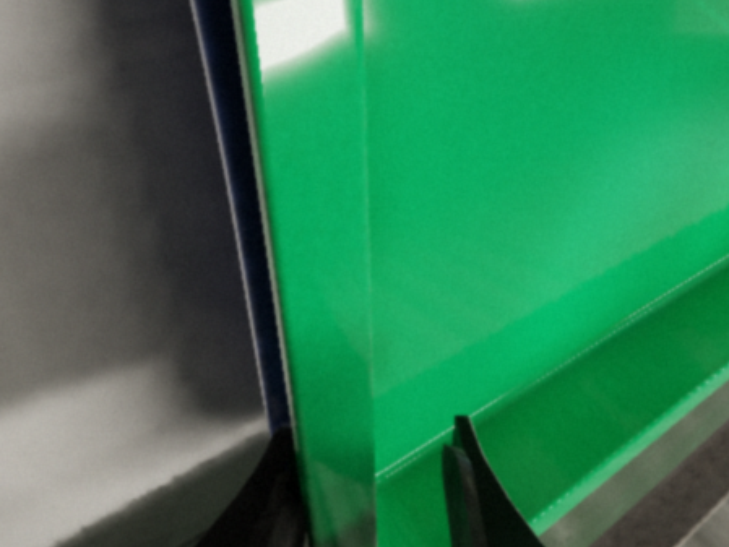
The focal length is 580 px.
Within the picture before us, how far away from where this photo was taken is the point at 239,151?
8.2 centimetres

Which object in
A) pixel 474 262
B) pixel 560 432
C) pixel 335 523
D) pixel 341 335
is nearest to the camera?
pixel 341 335

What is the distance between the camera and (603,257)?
0.18 m

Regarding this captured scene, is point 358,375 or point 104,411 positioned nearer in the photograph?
point 358,375

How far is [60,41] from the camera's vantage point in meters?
0.09

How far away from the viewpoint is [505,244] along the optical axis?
143 mm

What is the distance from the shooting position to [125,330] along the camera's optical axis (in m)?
0.14

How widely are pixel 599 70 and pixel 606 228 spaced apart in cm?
5.3

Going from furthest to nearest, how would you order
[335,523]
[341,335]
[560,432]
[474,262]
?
[560,432] → [474,262] → [335,523] → [341,335]

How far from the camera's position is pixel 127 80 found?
101 mm

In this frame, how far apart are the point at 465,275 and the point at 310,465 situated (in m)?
0.07

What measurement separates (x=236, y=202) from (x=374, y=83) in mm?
32

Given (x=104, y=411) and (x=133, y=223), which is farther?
(x=104, y=411)

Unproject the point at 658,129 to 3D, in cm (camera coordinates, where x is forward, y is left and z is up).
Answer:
(15.8, -8.3, 4.1)

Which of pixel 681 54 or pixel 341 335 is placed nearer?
pixel 341 335

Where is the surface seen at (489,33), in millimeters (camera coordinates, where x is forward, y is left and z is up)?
(107, -24, 46)

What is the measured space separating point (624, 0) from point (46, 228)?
0.13 meters

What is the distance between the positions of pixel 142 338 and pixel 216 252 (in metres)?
0.03

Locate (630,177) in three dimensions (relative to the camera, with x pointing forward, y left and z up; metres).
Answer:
(0.162, -0.077, 0.028)

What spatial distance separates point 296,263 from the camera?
6.8cm

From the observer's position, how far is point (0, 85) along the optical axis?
0.09 m

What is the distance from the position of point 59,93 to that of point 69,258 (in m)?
0.03

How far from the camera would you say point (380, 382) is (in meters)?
0.14
